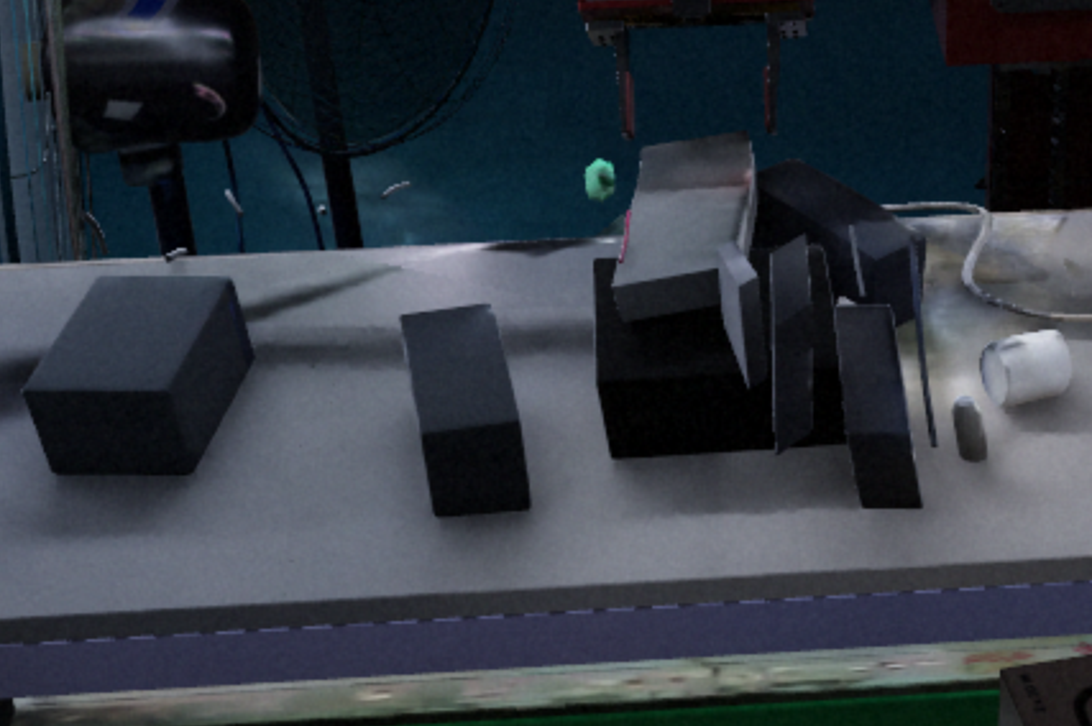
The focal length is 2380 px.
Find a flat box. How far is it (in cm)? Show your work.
Position in the image: (671, 198)
Opposite edges: (632, 214), (751, 241)
Span in the image = √((751 - 632)² + (241 - 214)²) = 122 px
True span ≈ 8.0 cm
Depth = focal length · true span / span in the image = 2380 · 8.0 / 122 = 156.1 cm
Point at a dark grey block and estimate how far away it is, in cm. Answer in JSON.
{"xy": [134, 336], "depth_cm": 149.3}
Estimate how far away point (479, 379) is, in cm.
143.9
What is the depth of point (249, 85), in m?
2.369
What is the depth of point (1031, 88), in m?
2.452
